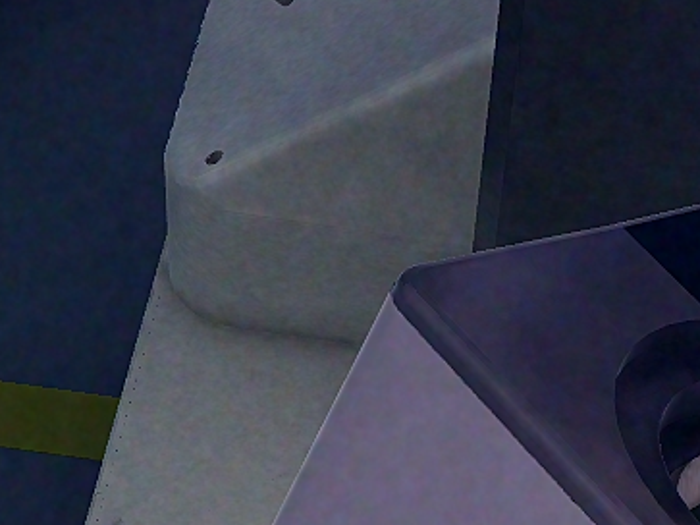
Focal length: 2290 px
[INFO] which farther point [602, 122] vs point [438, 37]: point [438, 37]
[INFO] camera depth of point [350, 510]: 424 millimeters
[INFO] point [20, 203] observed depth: 1694 millimeters
